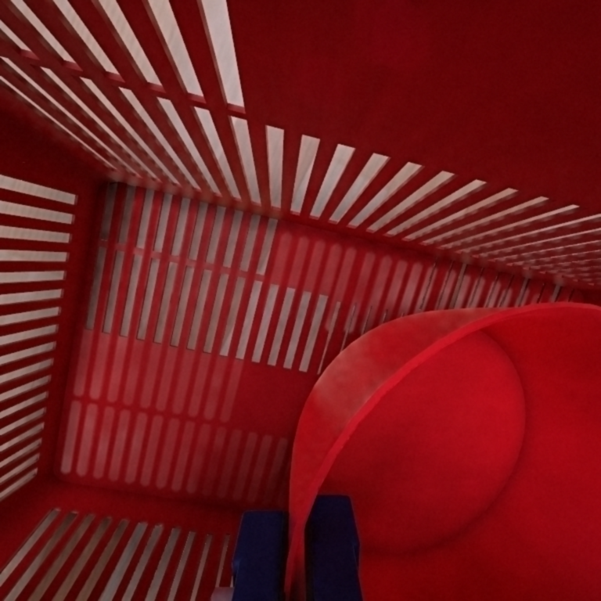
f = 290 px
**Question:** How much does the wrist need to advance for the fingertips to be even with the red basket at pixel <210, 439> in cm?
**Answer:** ~6.1 centimetres

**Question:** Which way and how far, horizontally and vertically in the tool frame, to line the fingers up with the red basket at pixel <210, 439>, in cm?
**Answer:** 4.3 centimetres left and 1.3 centimetres down

